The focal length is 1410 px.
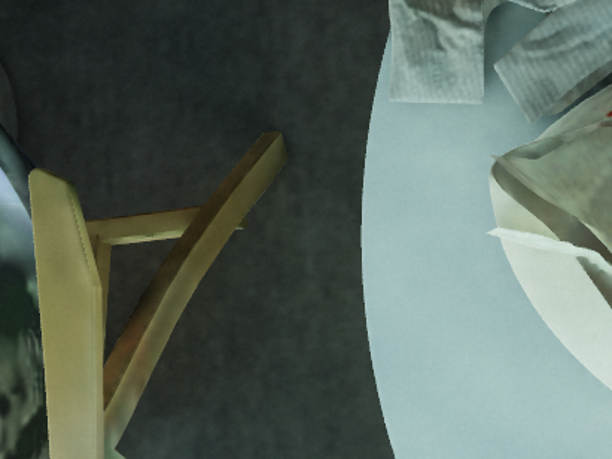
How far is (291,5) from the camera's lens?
1.85 meters

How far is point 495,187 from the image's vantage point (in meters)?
0.82

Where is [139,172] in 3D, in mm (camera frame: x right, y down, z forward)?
(-224, -76, 1901)

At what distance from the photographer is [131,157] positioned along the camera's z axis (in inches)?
75.07

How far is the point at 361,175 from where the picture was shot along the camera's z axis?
1.79 m

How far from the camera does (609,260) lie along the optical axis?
0.92m

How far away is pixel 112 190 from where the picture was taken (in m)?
1.91

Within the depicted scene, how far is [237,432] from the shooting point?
1.82 m

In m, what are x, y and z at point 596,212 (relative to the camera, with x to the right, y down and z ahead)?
(0.175, -0.010, 0.845)

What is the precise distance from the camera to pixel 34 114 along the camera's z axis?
196.4cm

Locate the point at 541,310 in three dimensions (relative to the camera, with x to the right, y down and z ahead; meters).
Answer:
(0.141, 0.049, 0.842)

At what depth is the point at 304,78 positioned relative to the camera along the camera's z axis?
183.2cm
